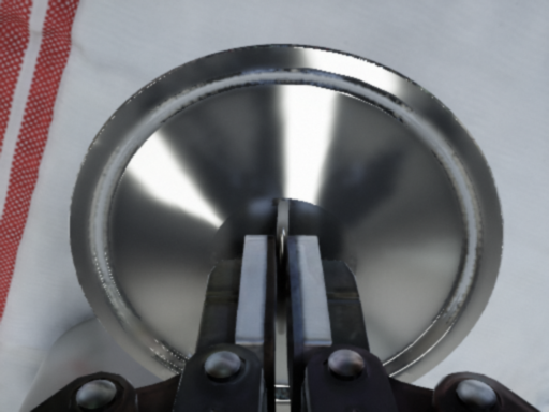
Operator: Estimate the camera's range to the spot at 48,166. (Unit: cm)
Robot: 22.4 cm.
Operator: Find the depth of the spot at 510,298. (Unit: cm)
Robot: Roughly 24.9 cm.
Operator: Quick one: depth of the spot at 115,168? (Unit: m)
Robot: Looks like 0.136 m.
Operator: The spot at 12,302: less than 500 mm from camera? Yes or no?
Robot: Yes
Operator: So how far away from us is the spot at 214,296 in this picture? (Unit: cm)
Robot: 11.9 cm, roughly.
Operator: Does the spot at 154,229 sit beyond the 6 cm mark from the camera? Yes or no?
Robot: Yes
